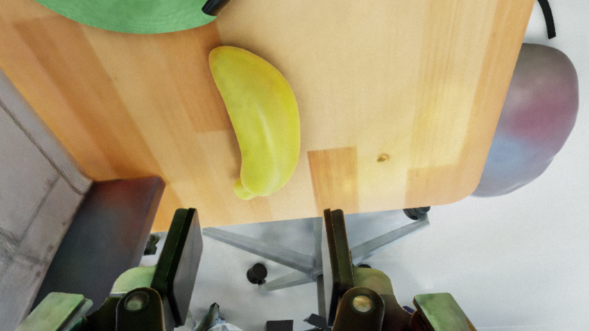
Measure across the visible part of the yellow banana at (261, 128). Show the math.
Real span ≈ 7.3 cm
Edges: (246, 50), (274, 192)
Span in the image = √((274 - 246)² + (192 - 50)²) = 145 px
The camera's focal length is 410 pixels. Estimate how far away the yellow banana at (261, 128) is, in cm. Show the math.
Distance from the camera = focal length × real span / span in the image = 410 × 7.3 / 145 = 20.6 cm
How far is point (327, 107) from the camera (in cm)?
21.4
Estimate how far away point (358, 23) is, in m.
0.179
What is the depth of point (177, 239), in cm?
13.2
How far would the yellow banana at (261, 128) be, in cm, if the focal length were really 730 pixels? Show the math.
Distance from the camera = focal length × real span / span in the image = 730 × 7.3 / 145 = 36.8 cm
